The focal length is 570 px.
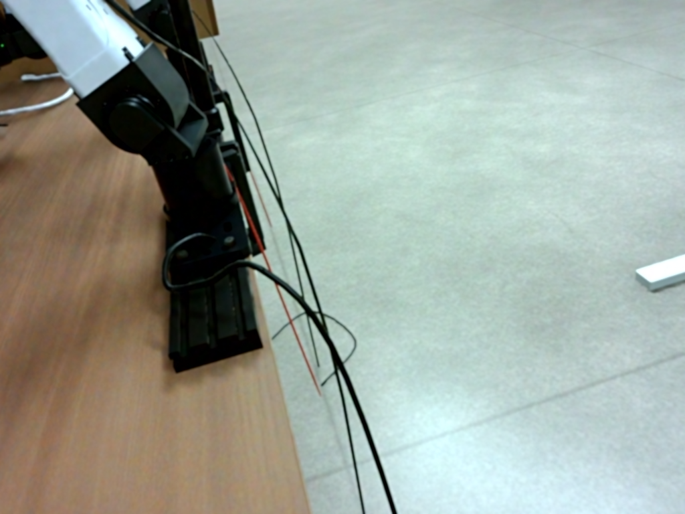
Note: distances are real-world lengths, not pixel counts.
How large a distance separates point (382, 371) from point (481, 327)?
284mm

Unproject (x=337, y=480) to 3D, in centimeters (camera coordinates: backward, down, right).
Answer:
(-116.2, 45.1, -1.0)

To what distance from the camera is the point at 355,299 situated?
165.3cm

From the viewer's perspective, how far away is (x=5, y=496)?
1.092 ft

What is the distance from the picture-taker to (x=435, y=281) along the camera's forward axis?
1.659 m

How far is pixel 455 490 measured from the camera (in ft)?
3.600

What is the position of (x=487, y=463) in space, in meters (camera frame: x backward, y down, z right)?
(-1.134, 0.407, 0.287)

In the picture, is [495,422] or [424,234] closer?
[495,422]

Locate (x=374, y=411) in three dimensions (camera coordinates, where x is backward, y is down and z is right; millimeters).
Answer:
(-1294, 349, 72)

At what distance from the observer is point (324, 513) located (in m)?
1.105

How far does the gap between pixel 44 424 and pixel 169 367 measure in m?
0.085

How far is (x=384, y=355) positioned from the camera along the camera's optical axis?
1439 mm

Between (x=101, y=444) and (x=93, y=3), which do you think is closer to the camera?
(x=101, y=444)

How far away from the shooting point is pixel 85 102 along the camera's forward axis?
45.7cm

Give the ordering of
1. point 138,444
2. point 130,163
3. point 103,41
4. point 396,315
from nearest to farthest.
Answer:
point 138,444, point 103,41, point 130,163, point 396,315

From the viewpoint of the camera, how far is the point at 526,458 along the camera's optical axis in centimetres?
112.9

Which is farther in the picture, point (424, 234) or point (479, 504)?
point (424, 234)

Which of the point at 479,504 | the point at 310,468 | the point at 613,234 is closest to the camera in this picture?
the point at 479,504

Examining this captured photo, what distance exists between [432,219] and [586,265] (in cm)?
53.3

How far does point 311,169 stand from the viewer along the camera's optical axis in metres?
2.475

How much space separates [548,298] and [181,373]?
1.292 metres

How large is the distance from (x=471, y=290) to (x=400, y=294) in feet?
0.648

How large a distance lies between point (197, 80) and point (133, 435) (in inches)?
19.32
